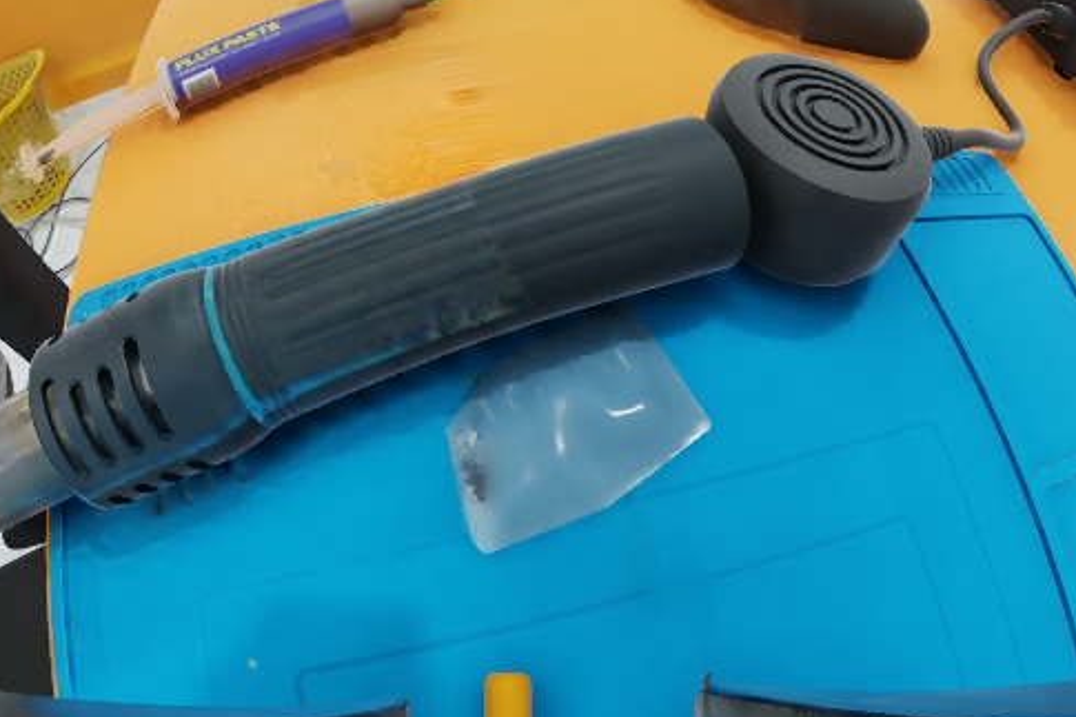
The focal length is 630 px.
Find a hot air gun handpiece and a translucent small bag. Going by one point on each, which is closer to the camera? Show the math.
Hot air gun handpiece: at (495, 254), depth: about 10.6 cm
Translucent small bag: at (586, 380), depth: about 12.8 cm
Comparison: 10.6 < 12.8
Closer: hot air gun handpiece
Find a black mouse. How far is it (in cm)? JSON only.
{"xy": [870, 7], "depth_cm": 17.2}
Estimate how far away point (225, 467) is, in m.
0.124
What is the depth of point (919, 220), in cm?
15.5
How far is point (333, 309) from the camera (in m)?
0.101
